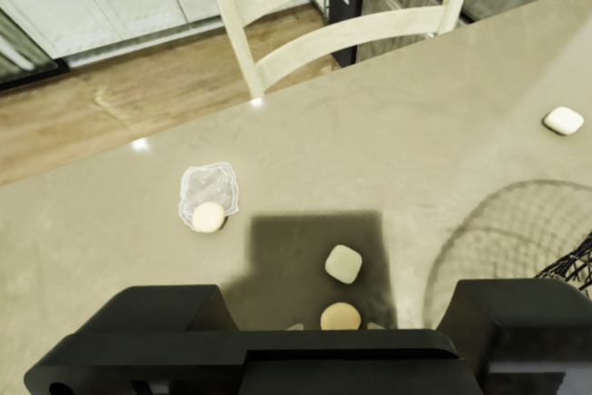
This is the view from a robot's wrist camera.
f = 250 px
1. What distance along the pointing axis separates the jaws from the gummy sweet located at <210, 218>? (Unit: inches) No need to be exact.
2 in
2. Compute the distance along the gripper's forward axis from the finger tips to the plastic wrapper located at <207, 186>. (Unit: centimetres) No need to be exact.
8 cm
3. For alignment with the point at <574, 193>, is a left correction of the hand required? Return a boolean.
false
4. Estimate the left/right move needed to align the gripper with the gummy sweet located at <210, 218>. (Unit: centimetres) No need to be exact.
left: 9 cm
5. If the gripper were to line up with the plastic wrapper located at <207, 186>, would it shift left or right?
left
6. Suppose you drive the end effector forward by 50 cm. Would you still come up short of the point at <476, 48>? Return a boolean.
false
